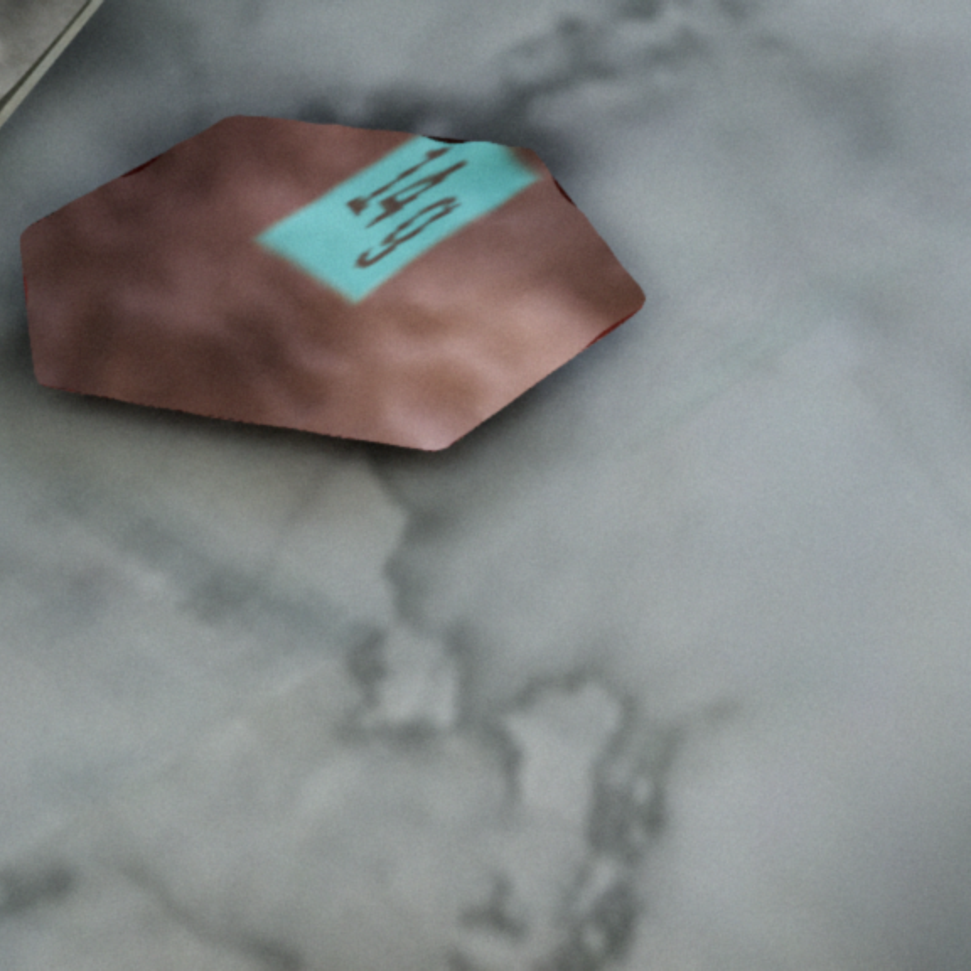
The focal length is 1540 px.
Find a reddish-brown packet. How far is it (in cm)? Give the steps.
Location: (181, 257)
Endpoints: (20, 244), (631, 316)
Apparent size = √((631 − 20)² + (316 − 244)²) = 615 px
Actual size ≈ 7.0 cm
Depth = focal length × actual size ÷ apparent size = 1540 × 7.0 ÷ 615 = 17.5 cm
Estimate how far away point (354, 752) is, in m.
0.17
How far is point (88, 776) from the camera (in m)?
0.17
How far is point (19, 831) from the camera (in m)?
0.17
